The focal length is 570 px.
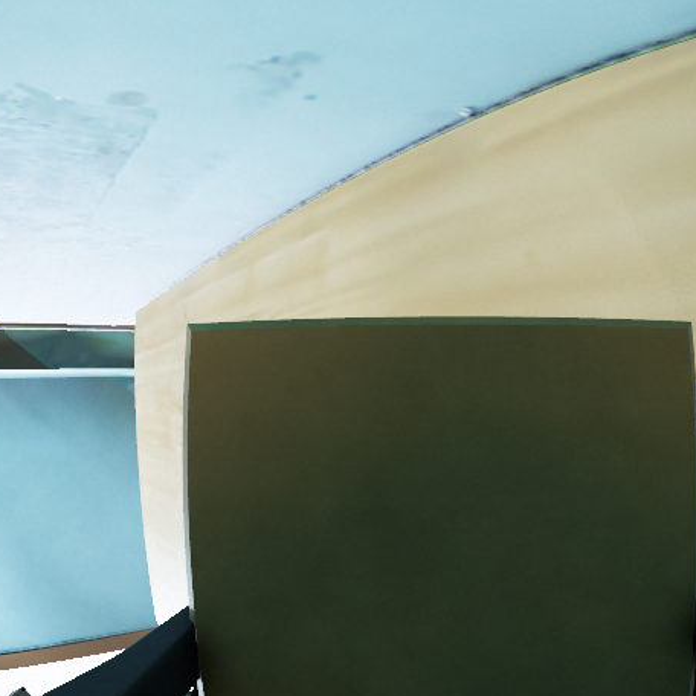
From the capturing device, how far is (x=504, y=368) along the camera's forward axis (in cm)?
8.4

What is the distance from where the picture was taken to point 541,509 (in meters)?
0.079

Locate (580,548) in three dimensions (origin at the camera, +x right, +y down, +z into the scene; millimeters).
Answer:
(35, 30, 77)

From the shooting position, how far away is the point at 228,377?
90 mm

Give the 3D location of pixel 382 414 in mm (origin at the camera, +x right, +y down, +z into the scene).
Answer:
(5, 10, 85)

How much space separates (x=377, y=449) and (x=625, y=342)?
0.043 metres

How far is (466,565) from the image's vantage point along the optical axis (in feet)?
0.260

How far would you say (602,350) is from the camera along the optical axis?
8.3cm

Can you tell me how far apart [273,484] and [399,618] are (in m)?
0.028

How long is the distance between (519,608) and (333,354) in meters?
0.048

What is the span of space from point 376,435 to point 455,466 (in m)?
0.013

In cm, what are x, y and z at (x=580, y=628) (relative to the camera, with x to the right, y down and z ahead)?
(3.5, 4.3, 7.5)

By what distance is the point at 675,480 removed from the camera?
0.077 meters

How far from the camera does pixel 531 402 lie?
0.083m

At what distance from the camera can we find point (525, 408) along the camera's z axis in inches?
3.26

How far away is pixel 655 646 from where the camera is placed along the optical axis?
0.072 metres

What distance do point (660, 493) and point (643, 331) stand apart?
26 millimetres
